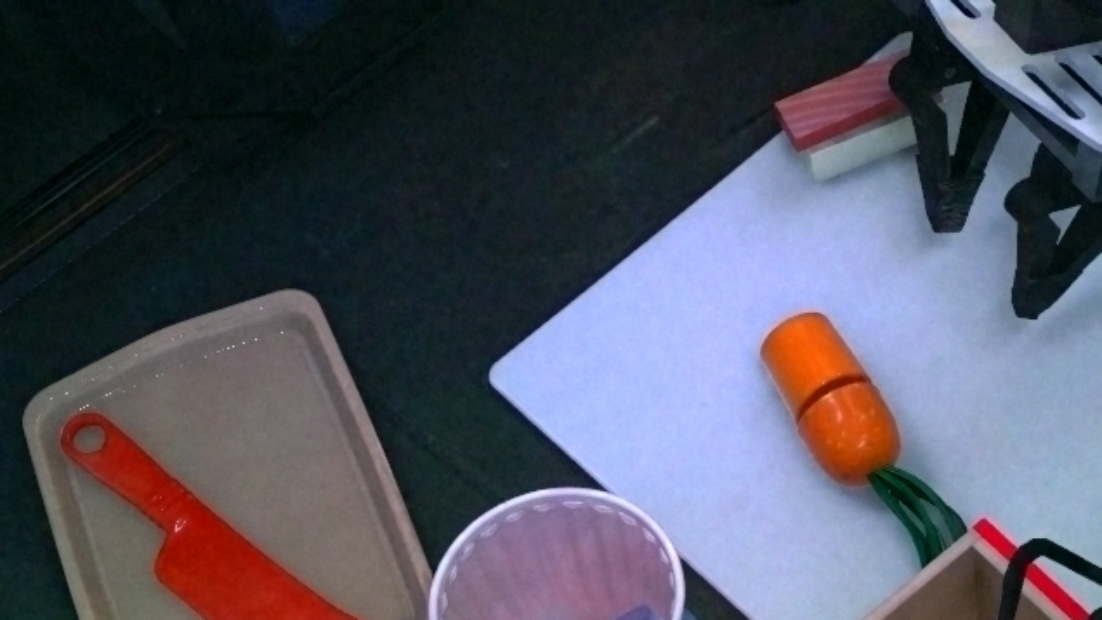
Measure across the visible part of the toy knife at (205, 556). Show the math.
True span ≈ 3.9 cm
Edge pixels: (175, 595), (229, 526)
Span in pixels = sqrt((229 - 175)^2 + (595 - 526)^2) = 88 px
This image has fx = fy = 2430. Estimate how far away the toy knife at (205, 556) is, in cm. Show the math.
Depth = focal length * true span / span in pixels = 2430 * 3.9 / 88 = 107.7 cm
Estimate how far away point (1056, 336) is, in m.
1.090
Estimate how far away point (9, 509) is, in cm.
112.9
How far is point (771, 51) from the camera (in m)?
1.212
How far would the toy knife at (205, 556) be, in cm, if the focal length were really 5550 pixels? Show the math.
Depth = focal length * true span / span in pixels = 5550 * 3.9 / 88 = 246.0 cm
